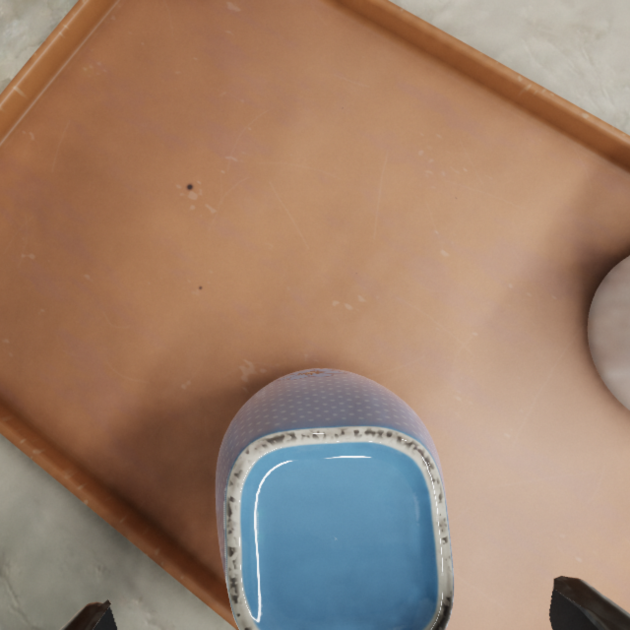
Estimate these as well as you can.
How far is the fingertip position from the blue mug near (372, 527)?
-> 1.9 cm
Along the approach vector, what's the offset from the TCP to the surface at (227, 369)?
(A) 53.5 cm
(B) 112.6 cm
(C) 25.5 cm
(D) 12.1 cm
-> D
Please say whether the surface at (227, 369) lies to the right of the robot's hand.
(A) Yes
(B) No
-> B
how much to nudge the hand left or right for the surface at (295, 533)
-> left 0.7 cm
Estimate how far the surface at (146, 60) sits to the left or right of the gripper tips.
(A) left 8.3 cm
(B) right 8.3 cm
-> A
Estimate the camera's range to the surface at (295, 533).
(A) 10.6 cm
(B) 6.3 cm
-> A
